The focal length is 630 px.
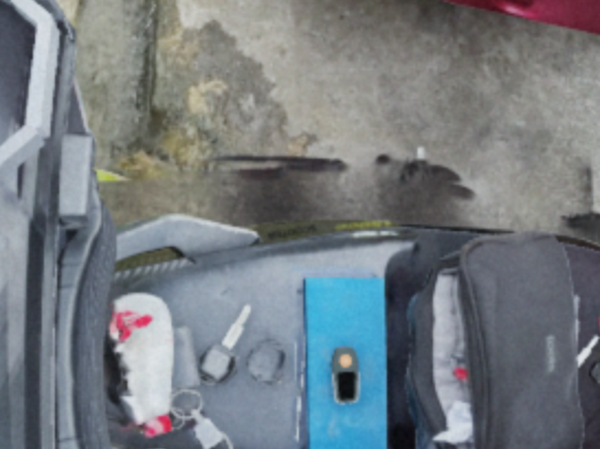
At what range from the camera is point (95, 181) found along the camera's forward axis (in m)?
0.361

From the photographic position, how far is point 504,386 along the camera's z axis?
52.9cm

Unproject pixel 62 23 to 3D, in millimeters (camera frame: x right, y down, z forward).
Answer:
(-125, -109, 306)

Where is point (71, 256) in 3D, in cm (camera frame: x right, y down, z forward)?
(-12.8, 1.7, 33.5)

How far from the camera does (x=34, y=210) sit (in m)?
0.289

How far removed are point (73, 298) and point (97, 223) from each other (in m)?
0.047

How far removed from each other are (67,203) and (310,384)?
37.9cm

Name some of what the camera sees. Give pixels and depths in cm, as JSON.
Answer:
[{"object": "key", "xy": [225, 370], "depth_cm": 60.4}, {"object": "dark pouch", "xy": [462, 412], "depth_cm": 53.4}]

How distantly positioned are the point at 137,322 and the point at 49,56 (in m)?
0.349

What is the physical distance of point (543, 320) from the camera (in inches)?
21.89

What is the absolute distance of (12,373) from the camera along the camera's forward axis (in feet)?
0.854

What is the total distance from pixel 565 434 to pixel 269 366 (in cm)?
31.2

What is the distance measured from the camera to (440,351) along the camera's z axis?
0.560m

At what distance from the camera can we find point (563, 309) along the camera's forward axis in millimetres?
581

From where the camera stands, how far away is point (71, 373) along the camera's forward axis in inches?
12.97
